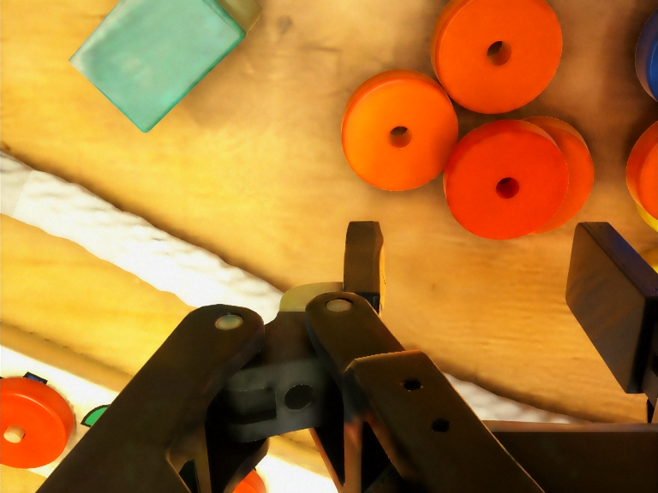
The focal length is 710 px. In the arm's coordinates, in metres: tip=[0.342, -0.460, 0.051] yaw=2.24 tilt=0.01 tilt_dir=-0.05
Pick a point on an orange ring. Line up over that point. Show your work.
Orange ring: at (403, 87)
Where the gripper would land: (442, 162)
Error right in the picture ≈ -0.013 m
Error up in the picture ≈ 0.023 m
Picture right, in the arm's axes = (cos(yaw), sin(yaw)) = (cos(2.24), sin(2.24)) = (-0.620, 0.784)
Picture up, in the arm's axes = (-sin(yaw), cos(yaw)) = (-0.784, -0.620)
Move = error right × picture right + error up × picture up = -0.013 × (-0.620, 0.784) + 0.023 × (-0.784, -0.620) = (-0.010, -0.024) m
Goal = tip + move = (0.342, -0.460) + (-0.010, -0.024) = (0.332, -0.484) m
Distance to move = √((-0.010)² + (-0.024)²) = 0.026 m
Lined up before the move (within 0.02 m)? 0.026 ≥ 0.02, so no
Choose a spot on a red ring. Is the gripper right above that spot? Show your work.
Red ring: at (528, 208)
Where the gripper would land: (442, 162)
Error right in the picture ≈ 0.026 m
Error up in the picture ≈ -0.012 m
Picture right, in the arm's axes = (cos(yaw), sin(yaw)) = (cos(2.24), sin(2.24)) = (-0.620, 0.784)
Picture up, in the arm's axes = (-sin(yaw), cos(yaw)) = (-0.784, -0.620)
Move = error right × picture right + error up × picture up = 0.026 × (-0.620, 0.784) + (-0.012) × (-0.784, -0.620) = (-0.007, 0.028) m
Goal = tip + move = (0.342, -0.460) + (-0.007, 0.028) = (0.335, -0.432) m
Distance to move = √((-0.007)² + 0.028²) = 0.029 m
Lined up (within 0.02 m)? 0.029 ≥ 0.02, so no
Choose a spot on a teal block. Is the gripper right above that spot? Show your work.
Teal block: at (133, 65)
Where the gripper would land: (442, 162)
Error right in the picture ≈ -0.085 m
Error up in the picture ≈ 0.036 m
Picture right, in the arm's axes = (cos(yaw), sin(yaw)) = (cos(2.24), sin(2.24)) = (-0.620, 0.784)
Picture up, in the arm's axes = (-sin(yaw), cos(yaw)) = (-0.784, -0.620)
Move = error right × picture right + error up × picture up = -0.085 × (-0.620, 0.784) + 0.036 × (-0.784, -0.620) = (0.024, -0.089) m
Goal = tip + move = (0.342, -0.460) + (0.024, -0.089) = (0.366, -0.549) m
Distance to move = √(0.024² + (-0.089)²) = 0.092 m
Lined up (within 0.02 m)? 0.092 ≥ 0.02, so no
